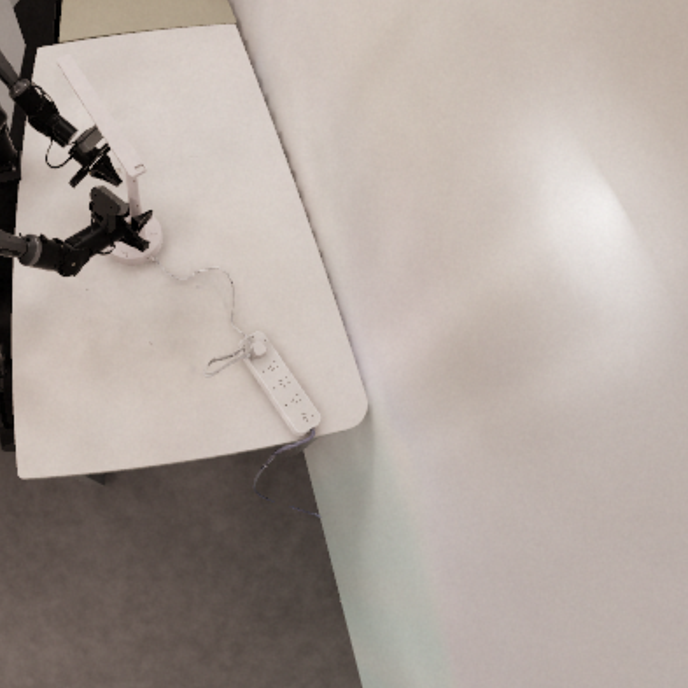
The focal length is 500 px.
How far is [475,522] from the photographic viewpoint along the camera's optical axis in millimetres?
764

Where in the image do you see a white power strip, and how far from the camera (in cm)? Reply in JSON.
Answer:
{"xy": [263, 352], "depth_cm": 102.4}

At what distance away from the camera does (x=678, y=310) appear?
0.381 m

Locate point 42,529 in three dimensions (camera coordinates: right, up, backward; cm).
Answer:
(-97.3, -67.9, -141.2)

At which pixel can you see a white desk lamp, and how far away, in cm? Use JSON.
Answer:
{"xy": [97, 114], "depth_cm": 79.5}

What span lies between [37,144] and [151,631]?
61.65 inches

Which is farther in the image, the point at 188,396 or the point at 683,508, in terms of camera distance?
the point at 188,396

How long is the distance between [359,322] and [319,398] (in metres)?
0.183

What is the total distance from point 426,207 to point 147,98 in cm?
100.3

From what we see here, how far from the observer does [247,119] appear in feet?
4.312

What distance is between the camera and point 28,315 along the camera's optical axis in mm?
948

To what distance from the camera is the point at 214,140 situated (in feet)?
4.118

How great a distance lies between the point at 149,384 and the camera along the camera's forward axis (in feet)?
3.214

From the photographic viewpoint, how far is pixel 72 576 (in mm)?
1389

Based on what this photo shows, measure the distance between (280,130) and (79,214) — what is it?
63.1 centimetres

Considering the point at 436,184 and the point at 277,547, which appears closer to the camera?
the point at 436,184

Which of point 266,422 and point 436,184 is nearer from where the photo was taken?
point 436,184

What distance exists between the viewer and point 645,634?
435 millimetres

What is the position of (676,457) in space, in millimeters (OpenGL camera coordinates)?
(317, -119, -402)
